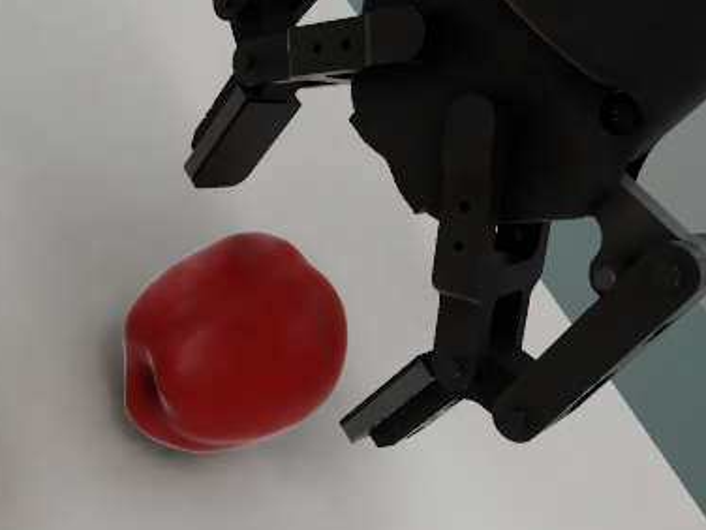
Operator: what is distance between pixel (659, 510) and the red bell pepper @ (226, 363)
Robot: 277 millimeters
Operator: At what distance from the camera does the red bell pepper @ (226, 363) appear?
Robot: 210 millimeters
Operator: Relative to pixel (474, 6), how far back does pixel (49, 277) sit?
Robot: 87 millimeters
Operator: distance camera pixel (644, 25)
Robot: 134 millimeters
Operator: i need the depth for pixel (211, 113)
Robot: 232 millimeters
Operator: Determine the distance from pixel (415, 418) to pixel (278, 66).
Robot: 99 millimeters
